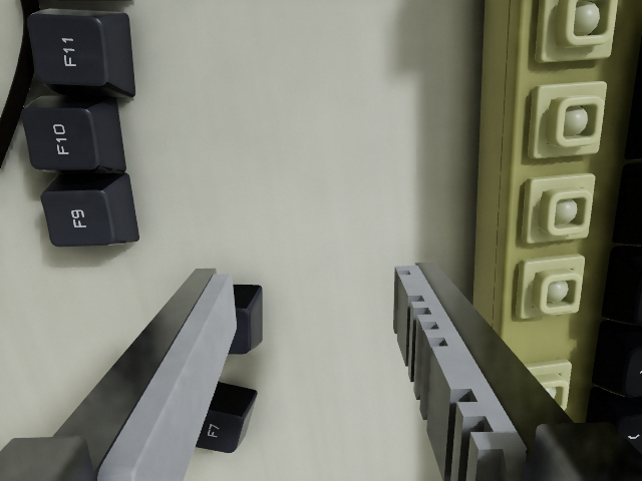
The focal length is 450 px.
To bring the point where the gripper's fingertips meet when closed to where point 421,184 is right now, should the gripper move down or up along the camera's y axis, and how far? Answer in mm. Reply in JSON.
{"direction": "up", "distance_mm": 25}

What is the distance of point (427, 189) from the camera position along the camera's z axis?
4.53 inches

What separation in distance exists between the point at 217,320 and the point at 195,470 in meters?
0.102

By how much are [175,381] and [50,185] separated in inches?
3.14

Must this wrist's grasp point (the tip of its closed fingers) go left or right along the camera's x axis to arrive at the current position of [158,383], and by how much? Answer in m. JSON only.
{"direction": "left", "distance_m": 0.016}

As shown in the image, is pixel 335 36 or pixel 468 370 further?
pixel 335 36

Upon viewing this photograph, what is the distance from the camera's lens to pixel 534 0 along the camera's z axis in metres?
0.086

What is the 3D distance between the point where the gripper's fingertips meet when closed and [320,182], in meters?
0.043

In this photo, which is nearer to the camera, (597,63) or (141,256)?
(597,63)

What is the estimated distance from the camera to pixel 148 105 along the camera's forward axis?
0.351ft

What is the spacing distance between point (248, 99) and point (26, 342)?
93 millimetres

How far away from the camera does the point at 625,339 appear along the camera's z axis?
10.3 centimetres

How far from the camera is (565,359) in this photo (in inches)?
4.41

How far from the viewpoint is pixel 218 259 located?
120 mm

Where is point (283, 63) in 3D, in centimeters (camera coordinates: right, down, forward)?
(-0.9, -4.2, 10.5)

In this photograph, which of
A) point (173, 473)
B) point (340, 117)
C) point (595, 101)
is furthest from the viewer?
point (340, 117)

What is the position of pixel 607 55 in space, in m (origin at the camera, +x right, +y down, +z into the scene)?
(0.056, -0.036, 0.088)

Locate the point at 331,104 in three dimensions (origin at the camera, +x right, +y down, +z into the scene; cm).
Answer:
(0.3, -3.3, 10.8)

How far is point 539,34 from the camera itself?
0.086 metres

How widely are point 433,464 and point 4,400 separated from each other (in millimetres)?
133

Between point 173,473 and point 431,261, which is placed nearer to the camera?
point 173,473

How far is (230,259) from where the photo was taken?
120 mm

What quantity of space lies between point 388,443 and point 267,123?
104 mm

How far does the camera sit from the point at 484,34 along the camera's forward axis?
0.333 ft

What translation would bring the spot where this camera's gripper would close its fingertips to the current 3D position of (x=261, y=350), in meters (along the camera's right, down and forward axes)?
(-0.016, 0.021, 0.050)

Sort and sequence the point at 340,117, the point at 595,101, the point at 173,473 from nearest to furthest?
the point at 173,473
the point at 595,101
the point at 340,117
